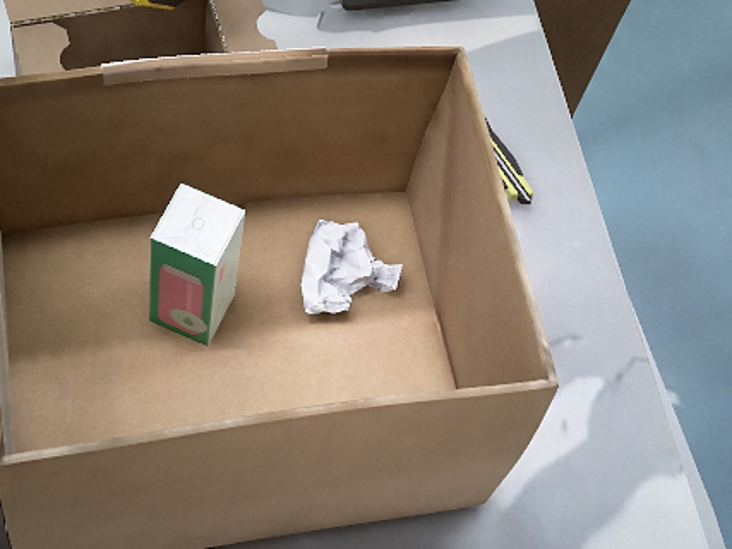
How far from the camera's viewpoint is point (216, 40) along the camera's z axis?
5.409 feet

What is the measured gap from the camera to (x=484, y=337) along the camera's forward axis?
149.3cm

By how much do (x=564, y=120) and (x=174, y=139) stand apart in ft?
1.632

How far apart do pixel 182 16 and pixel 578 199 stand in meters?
0.488

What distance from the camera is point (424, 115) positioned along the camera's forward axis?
1.577 meters

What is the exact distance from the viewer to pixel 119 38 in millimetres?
1671

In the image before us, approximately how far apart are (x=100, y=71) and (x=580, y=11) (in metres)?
1.011

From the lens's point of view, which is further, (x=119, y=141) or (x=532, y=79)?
(x=532, y=79)

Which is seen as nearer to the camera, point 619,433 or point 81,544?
point 81,544

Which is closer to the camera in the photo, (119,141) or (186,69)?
(186,69)

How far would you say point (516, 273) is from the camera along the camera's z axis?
53.86 inches

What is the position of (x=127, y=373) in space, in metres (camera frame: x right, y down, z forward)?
(-0.240, 0.099, 1.564)

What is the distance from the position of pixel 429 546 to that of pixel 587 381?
0.257 m

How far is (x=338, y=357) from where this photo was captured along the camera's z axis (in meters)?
1.603

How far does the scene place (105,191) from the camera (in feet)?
5.251

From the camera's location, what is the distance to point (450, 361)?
1.613 metres

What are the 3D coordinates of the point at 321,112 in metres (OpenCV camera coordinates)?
(-0.045, -0.163, 1.557)

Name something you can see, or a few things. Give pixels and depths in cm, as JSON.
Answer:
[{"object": "white crumpled packing paper", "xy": [328, 268], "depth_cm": 161.8}]
